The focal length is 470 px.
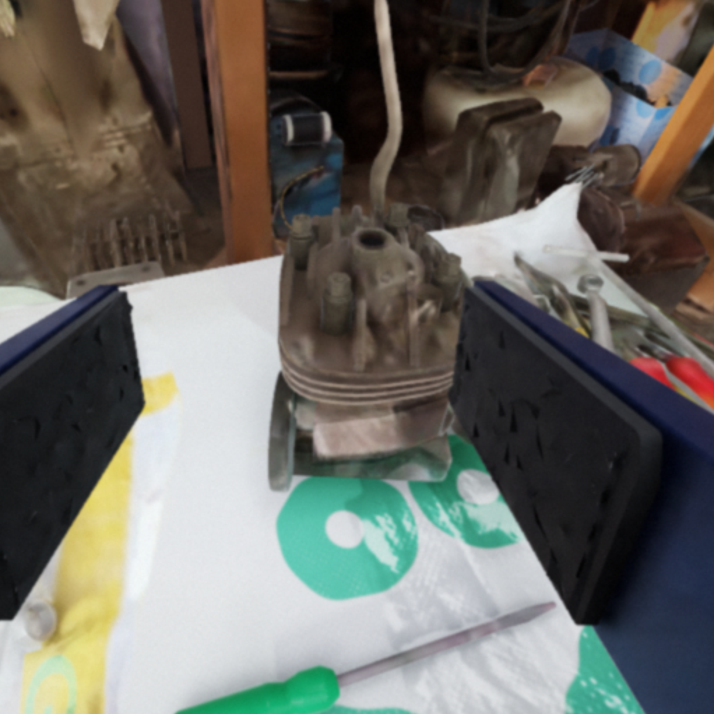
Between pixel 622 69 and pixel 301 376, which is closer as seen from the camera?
pixel 301 376

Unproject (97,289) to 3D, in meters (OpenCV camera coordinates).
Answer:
(-0.048, -0.012, 0.080)

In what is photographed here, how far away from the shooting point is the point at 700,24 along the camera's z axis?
112.3cm

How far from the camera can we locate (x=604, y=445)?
5.0 centimetres

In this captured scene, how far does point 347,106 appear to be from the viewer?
820 millimetres

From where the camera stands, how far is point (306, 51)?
0.749 m

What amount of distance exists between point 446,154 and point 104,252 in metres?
0.609

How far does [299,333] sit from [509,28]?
68.0cm

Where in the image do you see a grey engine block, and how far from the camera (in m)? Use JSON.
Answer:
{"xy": [340, 274], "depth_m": 0.228}

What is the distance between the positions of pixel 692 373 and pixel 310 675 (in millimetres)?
376

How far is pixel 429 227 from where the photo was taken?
2.354 feet

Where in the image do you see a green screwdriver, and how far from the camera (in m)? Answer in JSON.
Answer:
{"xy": [322, 688], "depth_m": 0.234}

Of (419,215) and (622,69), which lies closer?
(419,215)

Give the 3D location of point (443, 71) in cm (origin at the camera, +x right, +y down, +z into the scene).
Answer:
(14.5, -51.1, 87.2)

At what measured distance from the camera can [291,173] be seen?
67.2 centimetres

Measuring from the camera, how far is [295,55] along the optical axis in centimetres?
74.3

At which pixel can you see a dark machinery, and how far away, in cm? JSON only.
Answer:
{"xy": [530, 20], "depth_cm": 70.4}

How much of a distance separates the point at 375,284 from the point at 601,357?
194 millimetres

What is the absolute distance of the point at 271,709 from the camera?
22.5 centimetres

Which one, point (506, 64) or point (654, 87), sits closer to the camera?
point (506, 64)
